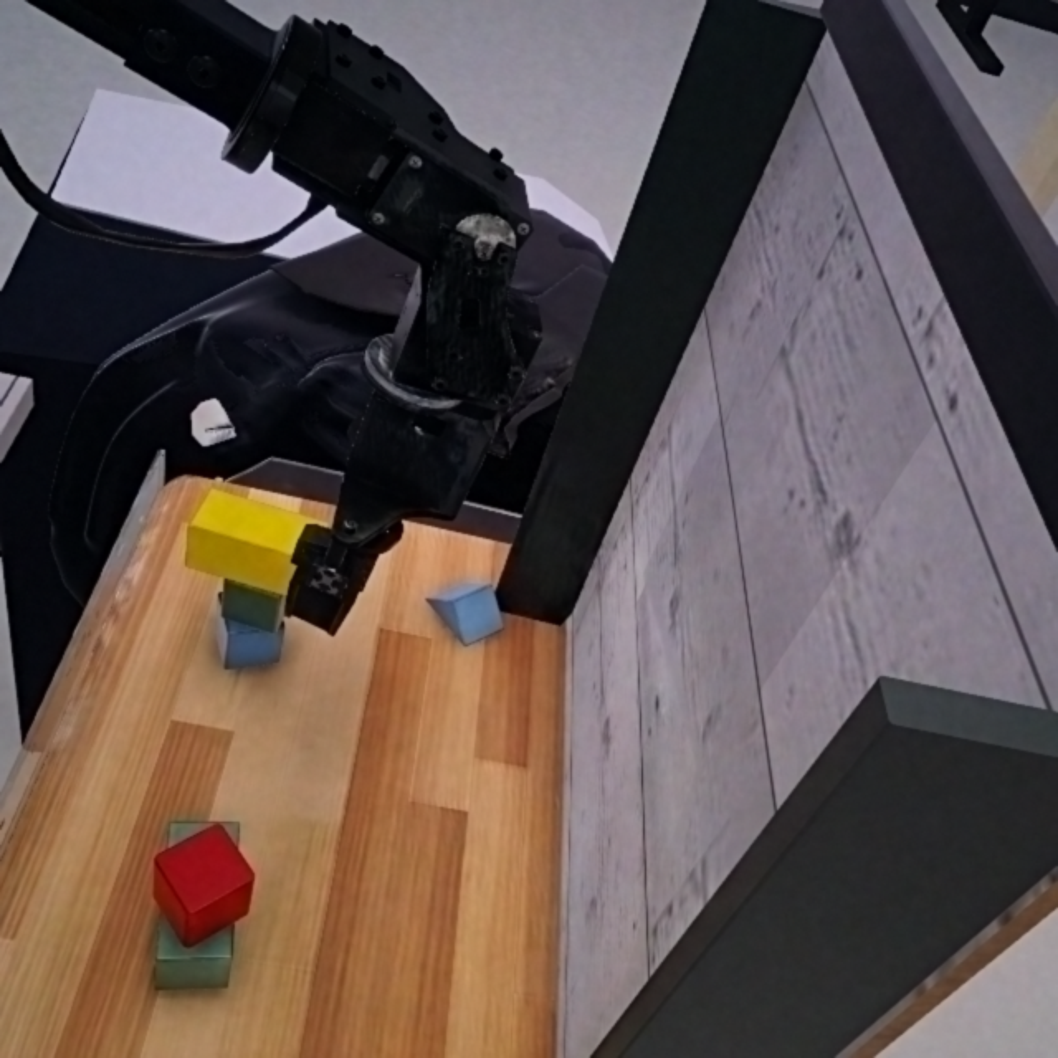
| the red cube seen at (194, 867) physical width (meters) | 0.040 |
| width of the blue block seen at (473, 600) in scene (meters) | 0.032 |
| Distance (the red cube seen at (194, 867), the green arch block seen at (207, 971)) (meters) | 0.047 |
